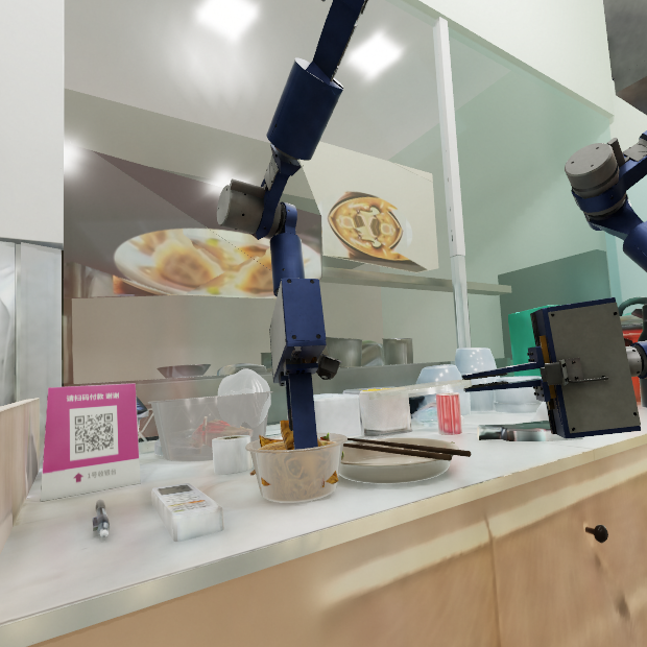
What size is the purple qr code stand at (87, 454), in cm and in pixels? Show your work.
Real size ≈ 15.5 cm
Edges: (84, 386), (90, 492)
Size in the image = sqrt((90 - 84)^2 + (492 - 386)^2) = 106 px
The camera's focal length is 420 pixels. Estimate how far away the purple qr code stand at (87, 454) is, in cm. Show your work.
Depth = focal length * real size / size in the image = 420 * 15.5 / 106 = 61.4 cm
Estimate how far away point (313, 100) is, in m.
0.458
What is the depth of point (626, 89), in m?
0.269
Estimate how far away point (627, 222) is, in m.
0.616
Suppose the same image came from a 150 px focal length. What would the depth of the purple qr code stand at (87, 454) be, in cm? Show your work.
Depth = focal length * real size / size in the image = 150 * 15.5 / 106 = 21.9 cm
